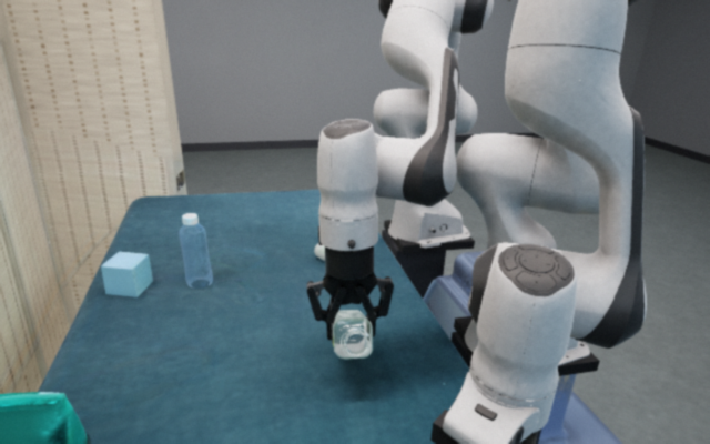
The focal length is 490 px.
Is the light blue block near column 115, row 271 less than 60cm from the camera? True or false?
False
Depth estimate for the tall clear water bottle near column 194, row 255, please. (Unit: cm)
104.6cm
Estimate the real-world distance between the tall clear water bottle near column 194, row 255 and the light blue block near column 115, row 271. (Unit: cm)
16.1cm
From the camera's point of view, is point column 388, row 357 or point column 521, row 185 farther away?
Point column 388, row 357
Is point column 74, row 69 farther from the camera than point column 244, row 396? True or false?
True
